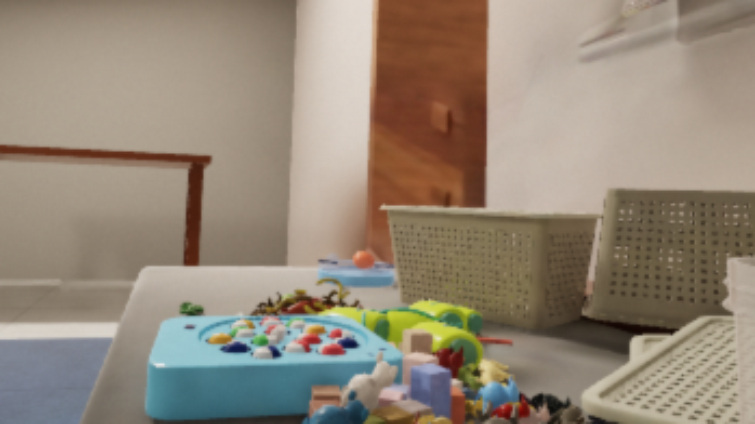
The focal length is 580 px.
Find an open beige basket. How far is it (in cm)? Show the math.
Pixel: (481, 243)
Opposite edges: (396, 263), (588, 271)
Apparent size = √((588 - 396)² + (271 - 263)²) = 192 px
True size ≈ 25.4 cm
Distance from the camera = focal length · true size / apparent size = 580 · 25.4 / 192 = 76.7 cm
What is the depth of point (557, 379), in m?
0.500
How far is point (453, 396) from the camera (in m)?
0.390
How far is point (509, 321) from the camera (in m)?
0.721
